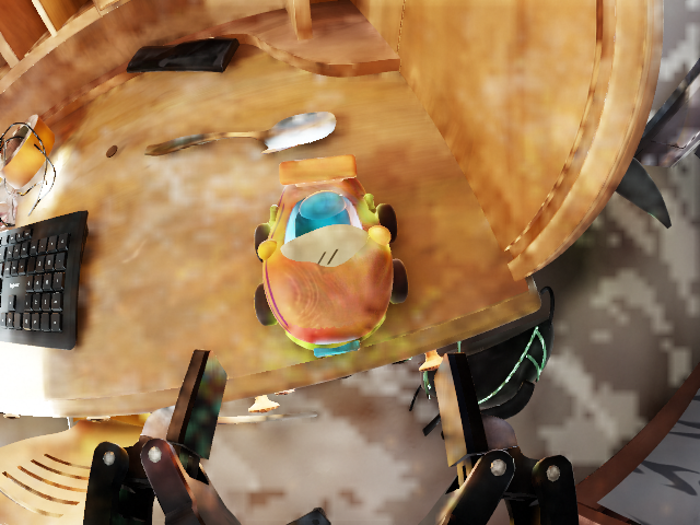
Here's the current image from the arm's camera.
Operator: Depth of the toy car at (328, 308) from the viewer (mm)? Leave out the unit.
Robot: 146
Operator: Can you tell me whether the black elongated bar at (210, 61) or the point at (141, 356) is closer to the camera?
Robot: point at (141, 356)
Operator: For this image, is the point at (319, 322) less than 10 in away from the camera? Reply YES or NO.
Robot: YES
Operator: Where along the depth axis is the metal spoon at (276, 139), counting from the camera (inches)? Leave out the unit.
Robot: 10.1
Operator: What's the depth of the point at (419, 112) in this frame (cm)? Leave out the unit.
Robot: 27.4
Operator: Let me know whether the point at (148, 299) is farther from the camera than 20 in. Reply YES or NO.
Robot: NO
